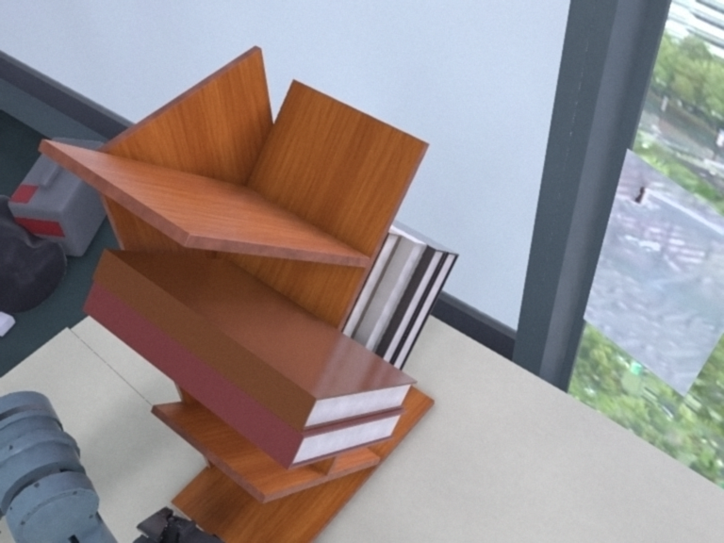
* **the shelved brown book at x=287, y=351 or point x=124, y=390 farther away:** Point x=124, y=390.
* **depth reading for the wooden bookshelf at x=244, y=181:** 769 millimetres.
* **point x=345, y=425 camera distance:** 588 millimetres.
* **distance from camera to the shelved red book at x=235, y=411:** 567 millimetres.
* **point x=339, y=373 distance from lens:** 604 millimetres.
